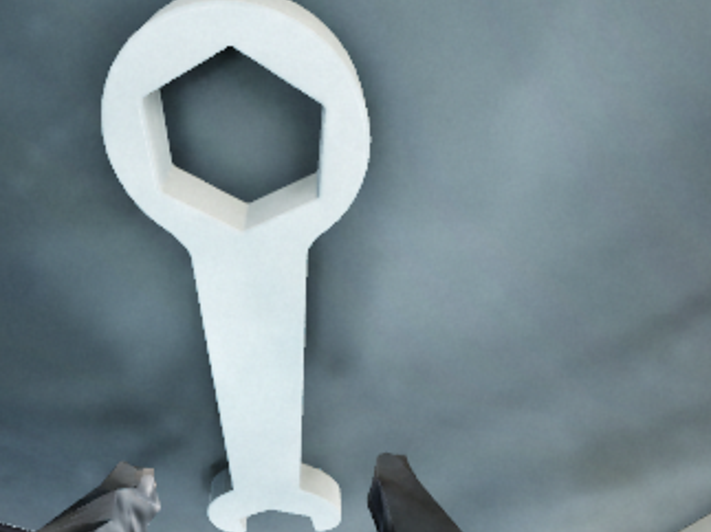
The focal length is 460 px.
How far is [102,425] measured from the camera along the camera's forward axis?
0.405 ft

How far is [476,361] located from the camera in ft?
0.376

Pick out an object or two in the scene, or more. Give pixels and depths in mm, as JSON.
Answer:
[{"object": "wrench", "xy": [252, 271], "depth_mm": 78}]

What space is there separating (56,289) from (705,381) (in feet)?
0.510

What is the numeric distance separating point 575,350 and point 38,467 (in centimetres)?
16.3

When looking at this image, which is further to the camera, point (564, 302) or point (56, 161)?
point (564, 302)

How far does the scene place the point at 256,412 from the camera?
106mm

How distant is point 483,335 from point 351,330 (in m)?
0.030

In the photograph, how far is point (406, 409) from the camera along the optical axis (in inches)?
4.98

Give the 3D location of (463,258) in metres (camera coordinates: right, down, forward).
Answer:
(0.020, -0.001, 0.093)

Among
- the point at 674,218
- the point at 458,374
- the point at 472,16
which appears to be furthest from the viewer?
the point at 458,374

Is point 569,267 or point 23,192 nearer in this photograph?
point 23,192

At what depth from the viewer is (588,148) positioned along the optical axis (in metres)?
0.080

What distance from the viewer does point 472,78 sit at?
7.1 centimetres

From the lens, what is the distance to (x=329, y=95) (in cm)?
6.1

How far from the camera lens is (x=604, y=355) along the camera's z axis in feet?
0.380

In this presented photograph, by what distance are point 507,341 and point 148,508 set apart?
0.285 feet

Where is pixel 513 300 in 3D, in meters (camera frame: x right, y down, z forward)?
(0.033, 0.008, 0.102)
